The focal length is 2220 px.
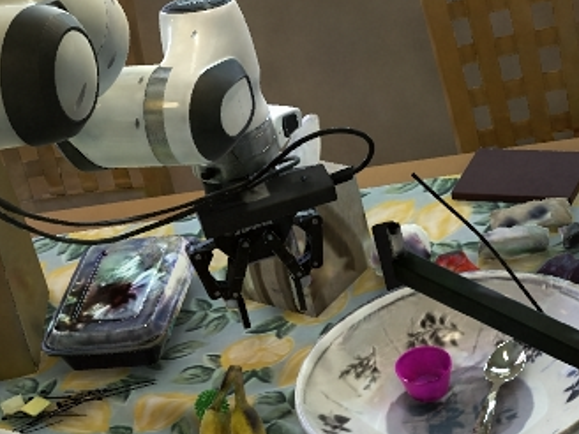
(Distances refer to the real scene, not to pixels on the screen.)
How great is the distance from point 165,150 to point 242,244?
19.8 centimetres

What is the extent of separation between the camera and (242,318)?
7.415ft

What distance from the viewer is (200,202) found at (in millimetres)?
2102

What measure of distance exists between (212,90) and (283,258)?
258mm

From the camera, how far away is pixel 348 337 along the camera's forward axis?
7.709 feet

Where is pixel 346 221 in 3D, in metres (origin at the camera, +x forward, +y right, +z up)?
(2.506, 0.065, -0.005)

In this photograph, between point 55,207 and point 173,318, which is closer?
point 173,318

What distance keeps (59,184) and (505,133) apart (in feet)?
2.260

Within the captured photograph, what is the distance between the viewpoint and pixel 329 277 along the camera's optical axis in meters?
2.497

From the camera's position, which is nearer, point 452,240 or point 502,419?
point 502,419

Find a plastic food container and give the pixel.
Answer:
(124,360)

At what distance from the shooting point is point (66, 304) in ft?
8.263

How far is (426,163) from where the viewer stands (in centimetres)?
274.2

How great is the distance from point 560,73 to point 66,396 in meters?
0.980

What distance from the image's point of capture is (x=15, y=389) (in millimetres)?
2500

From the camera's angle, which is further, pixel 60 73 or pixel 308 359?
pixel 308 359

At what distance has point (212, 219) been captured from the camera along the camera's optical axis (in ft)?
6.922

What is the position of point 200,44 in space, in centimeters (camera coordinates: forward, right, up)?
(207.6, -8.3, 16.1)
